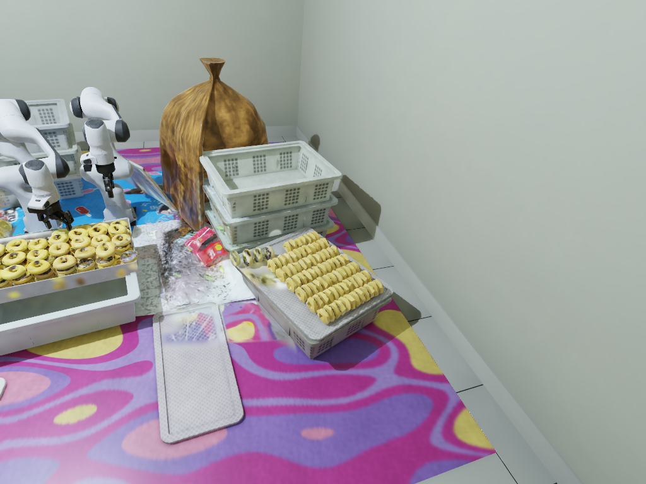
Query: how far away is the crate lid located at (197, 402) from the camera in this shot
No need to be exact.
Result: 1.4 metres
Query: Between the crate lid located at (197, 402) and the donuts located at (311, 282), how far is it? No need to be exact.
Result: 0.6 metres
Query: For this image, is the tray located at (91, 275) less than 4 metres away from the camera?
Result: Yes
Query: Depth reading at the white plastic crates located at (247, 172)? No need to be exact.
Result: 2.2 metres
